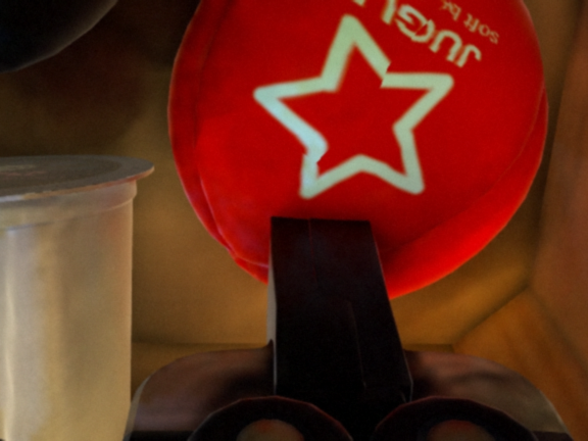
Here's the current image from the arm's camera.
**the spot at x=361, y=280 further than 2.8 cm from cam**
yes

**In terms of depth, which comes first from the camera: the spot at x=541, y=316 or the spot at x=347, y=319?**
spot at x=347, y=319

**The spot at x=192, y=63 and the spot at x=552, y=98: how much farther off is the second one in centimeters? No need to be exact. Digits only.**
4

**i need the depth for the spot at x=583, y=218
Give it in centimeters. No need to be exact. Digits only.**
12

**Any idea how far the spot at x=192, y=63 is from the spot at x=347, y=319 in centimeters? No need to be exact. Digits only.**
4

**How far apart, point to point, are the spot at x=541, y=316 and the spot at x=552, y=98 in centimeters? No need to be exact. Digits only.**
4

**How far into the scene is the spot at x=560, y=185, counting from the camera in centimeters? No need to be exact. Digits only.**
13

